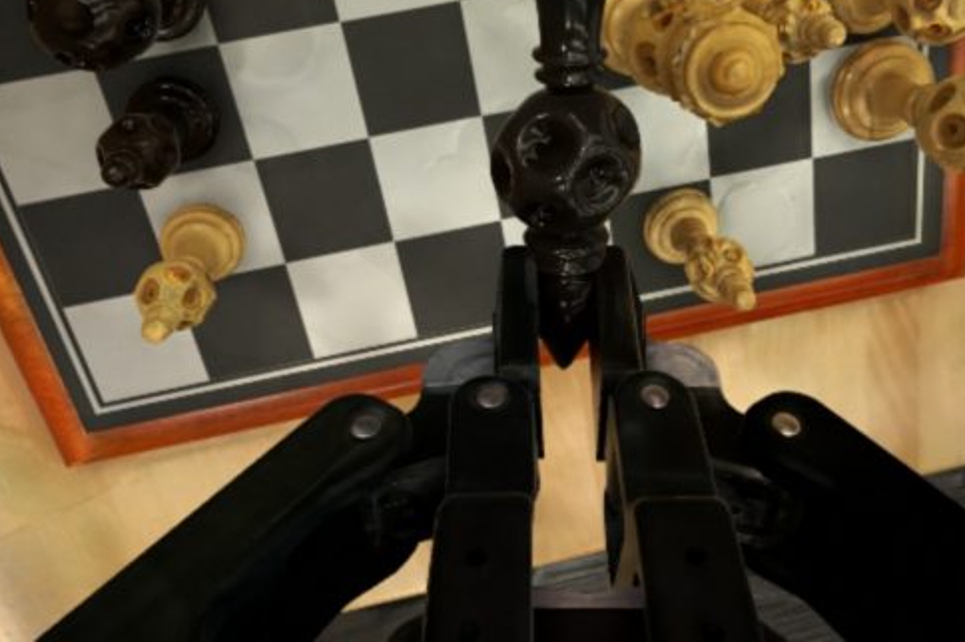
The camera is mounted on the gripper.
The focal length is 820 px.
- What direction, left or right, puts the gripper in line with the light pawn at [182, 284]?
A) left
B) right
- A
- How far must the arm move sideways so the gripper is aligned with the light wooden chess pawn at [672, 228]?
A) 0.046 m to the right
B) 0.046 m to the left
- A
